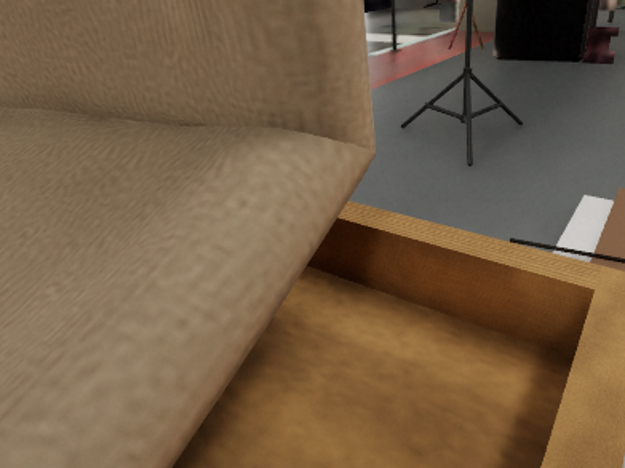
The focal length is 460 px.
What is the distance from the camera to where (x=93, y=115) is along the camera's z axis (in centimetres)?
11.4

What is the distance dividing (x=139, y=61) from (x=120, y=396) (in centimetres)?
6.5

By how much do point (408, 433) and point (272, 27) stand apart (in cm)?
6.5

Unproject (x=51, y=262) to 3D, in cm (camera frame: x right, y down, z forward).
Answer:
(-3.8, 0.4, 8.0)

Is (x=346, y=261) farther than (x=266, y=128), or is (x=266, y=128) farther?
(x=346, y=261)

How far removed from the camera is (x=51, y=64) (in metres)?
0.110

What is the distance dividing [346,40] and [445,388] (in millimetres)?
61

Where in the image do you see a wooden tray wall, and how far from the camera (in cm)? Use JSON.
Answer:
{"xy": [593, 427], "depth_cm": 5.3}

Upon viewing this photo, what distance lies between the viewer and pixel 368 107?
0.070 metres

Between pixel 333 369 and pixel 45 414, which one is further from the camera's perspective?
pixel 333 369

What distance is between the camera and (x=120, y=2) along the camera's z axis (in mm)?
87

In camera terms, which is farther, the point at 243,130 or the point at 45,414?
the point at 243,130

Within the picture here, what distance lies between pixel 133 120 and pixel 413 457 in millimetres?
86

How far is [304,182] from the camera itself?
2.55 inches

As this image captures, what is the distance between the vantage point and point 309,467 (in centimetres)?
7.4

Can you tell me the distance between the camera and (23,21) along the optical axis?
108mm

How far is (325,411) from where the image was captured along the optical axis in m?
0.082

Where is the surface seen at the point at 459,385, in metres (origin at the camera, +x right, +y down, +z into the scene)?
(0.027, 0.027, 0.082)
